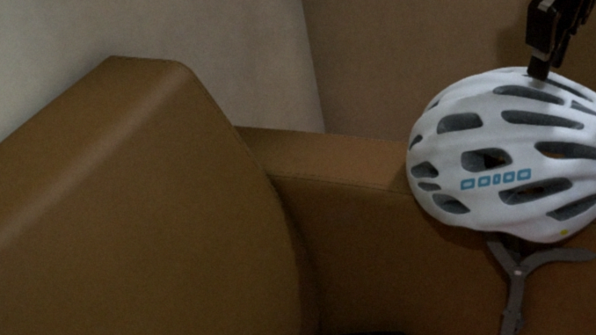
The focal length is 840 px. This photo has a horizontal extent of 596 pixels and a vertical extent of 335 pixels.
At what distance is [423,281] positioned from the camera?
102.6cm

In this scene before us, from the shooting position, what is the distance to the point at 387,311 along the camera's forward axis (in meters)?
1.089

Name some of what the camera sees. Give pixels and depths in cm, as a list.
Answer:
- white bike helmet [471, 124]: 87.1 cm

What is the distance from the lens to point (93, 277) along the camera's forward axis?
2.635ft

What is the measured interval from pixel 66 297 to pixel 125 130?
0.636 feet

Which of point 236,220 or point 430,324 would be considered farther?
point 430,324

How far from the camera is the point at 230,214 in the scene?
958 millimetres

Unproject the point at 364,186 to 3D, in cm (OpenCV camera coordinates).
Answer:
(7.8, 2.3, 98.2)

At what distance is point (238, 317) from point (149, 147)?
21.2 cm

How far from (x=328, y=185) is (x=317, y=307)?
196mm

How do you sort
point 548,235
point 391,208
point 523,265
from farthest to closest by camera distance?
1. point 391,208
2. point 523,265
3. point 548,235

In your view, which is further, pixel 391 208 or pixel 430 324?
pixel 430 324

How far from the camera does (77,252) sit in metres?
0.798

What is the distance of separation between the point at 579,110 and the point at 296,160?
35.6 centimetres

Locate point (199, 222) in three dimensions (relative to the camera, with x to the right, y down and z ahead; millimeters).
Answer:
(-107, 59, 918)

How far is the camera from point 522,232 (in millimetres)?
845

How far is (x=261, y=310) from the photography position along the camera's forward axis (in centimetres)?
97.3

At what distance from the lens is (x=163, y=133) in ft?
3.017
